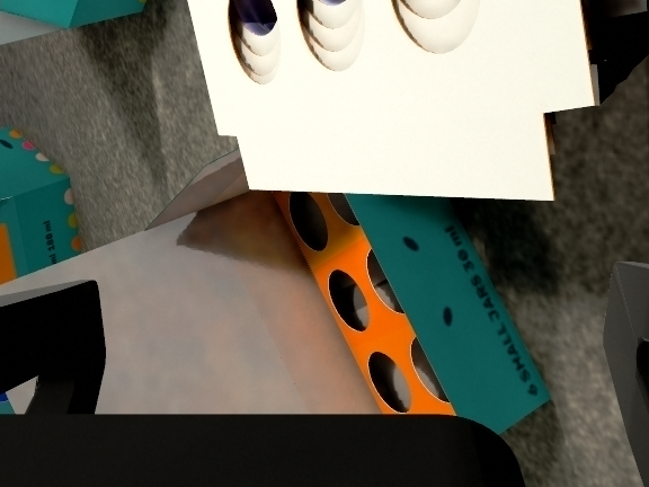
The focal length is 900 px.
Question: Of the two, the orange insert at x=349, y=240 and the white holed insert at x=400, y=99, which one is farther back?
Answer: orange insert

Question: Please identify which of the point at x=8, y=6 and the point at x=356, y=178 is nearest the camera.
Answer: point at x=356, y=178

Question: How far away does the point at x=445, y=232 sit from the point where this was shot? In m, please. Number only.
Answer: 0.49

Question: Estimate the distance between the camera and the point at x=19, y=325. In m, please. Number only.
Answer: 0.11

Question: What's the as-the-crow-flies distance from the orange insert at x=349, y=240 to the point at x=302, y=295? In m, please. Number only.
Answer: 0.08

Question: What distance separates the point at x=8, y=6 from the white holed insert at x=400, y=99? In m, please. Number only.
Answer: 0.44

